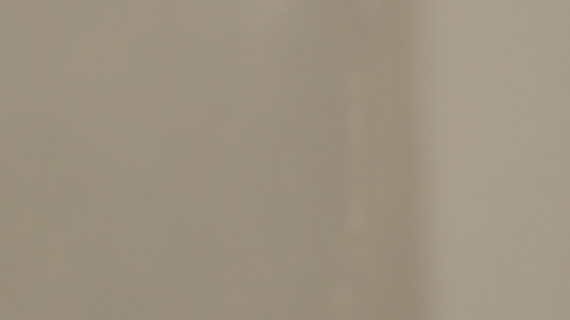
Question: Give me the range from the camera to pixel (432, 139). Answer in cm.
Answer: Its depth is about 14.2 cm.

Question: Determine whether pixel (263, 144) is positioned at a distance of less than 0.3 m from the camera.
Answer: Yes.

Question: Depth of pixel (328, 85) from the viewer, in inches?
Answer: Depth: 5.5 in.

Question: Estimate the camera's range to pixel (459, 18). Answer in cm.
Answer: About 13.9 cm.

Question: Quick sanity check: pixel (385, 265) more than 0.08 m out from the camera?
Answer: Yes.

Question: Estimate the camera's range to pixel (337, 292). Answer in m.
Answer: Estimated at 0.145 m.

